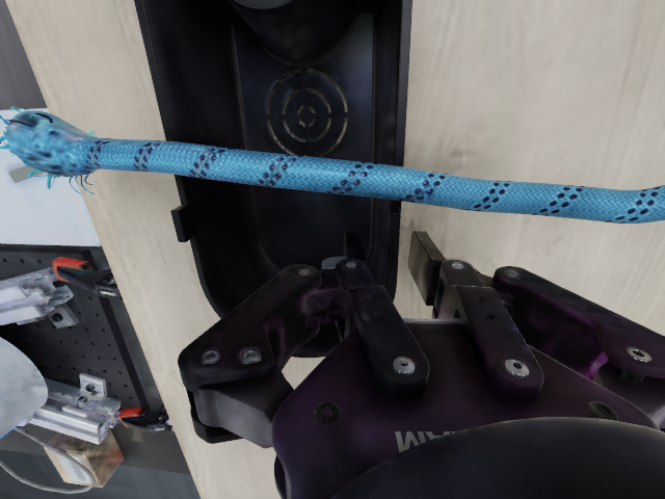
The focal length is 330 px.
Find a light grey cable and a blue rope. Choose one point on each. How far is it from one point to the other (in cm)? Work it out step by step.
Light grey cable: at (73, 461), depth ≈ 51.2 cm
Blue rope: at (67, 148), depth ≈ 13.4 cm
Difference across the image ≈ 47.8 cm
Depth difference = 51.2 - 13.4 = 37.8 cm
Straight-line distance = √(difference across the image² + depth difference²) = √(47.8² + 37.8²) = 60.9 cm
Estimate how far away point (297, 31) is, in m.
0.129
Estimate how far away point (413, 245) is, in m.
0.167
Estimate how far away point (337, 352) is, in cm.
8.6
